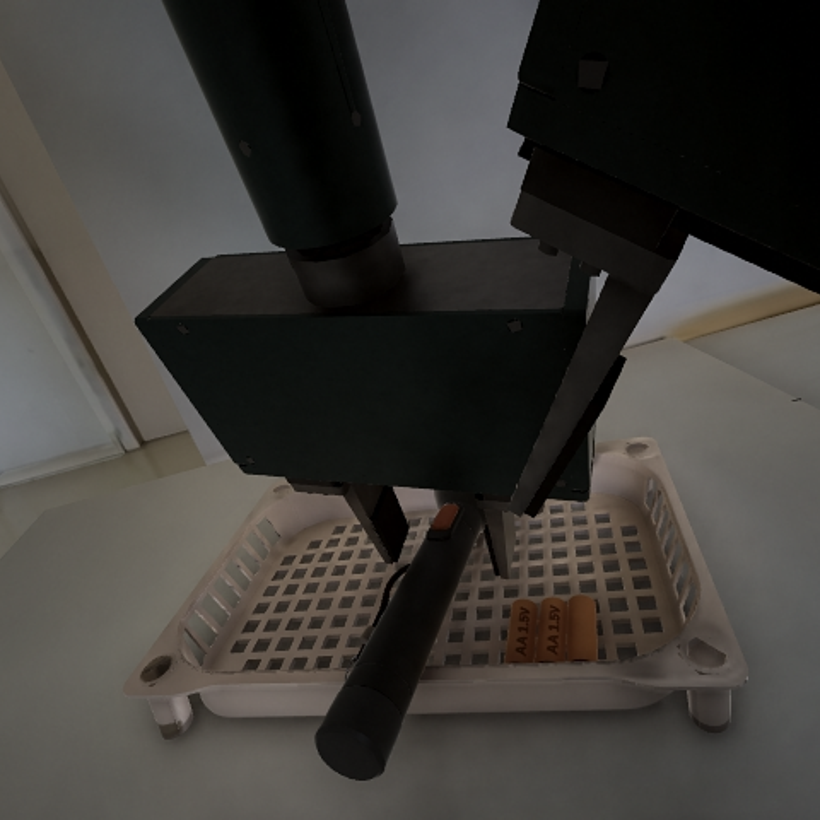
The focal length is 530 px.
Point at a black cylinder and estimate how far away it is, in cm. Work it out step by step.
Pixel: (342, 742)
Edge pixels: (324, 715), (392, 749)
Size in the image = √((392 − 324)² + (749 − 715)²) = 76 px
Physical size ≈ 2.7 cm
Distance from the camera = focal length × physical size ÷ size in the image = 530 × 2.7 ÷ 76 = 18.8 cm
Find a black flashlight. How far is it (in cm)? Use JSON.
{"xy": [438, 559], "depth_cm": 26.5}
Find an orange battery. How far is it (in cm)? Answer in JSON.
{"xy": [586, 631], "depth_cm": 25.0}
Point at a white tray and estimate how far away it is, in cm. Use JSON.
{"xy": [677, 653], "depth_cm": 21.3}
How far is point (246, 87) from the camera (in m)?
0.12
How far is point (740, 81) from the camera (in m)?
0.06
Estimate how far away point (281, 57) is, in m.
0.12
